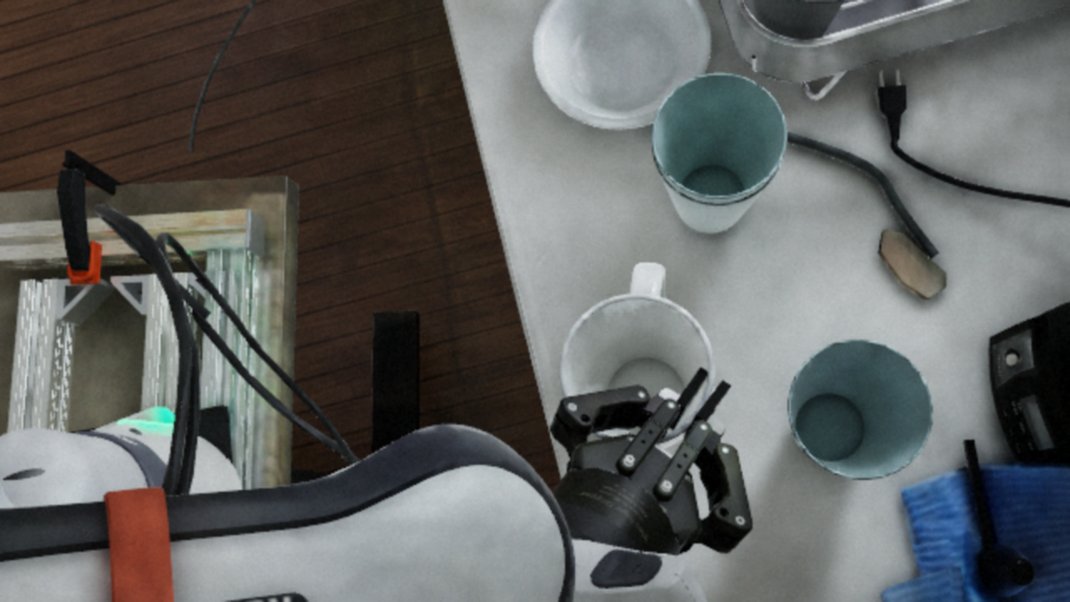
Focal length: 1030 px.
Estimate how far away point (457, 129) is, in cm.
183.7
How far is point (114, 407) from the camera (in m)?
0.977
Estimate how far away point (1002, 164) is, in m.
0.795
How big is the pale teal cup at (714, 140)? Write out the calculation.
Actual size ≈ 8.9 cm
Edges: (672, 183), (765, 90)
Size in pixels = √((765 − 672)² + (183 − 90)²) = 132 px
